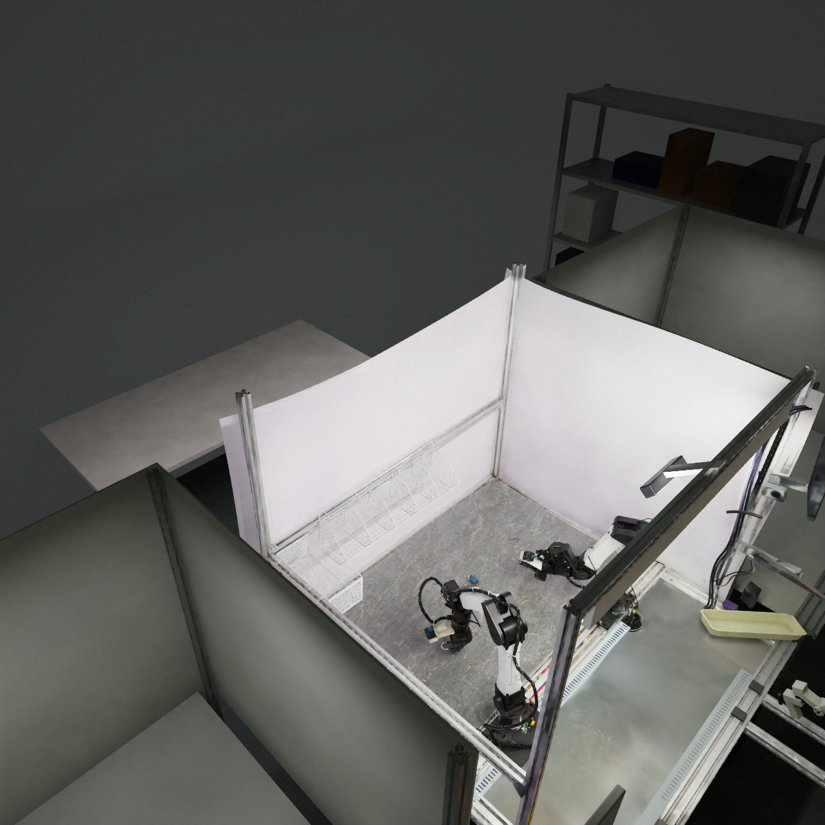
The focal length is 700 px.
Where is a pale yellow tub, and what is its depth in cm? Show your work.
Position in the image: (740, 626)
Edges: (702, 622), (802, 627)
Apparent span = sqrt((802 - 702)^2 + (627 - 622)^2) = 100 px
Actual span ≈ 33.2 cm
Distance = focal length * actual span / apparent span = 700 * 33.2 / 100 = 232.4 cm
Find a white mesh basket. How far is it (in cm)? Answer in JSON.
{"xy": [361, 587], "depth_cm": 216.7}
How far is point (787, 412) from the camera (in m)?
1.98
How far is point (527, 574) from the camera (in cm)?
265.5
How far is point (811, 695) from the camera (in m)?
2.05
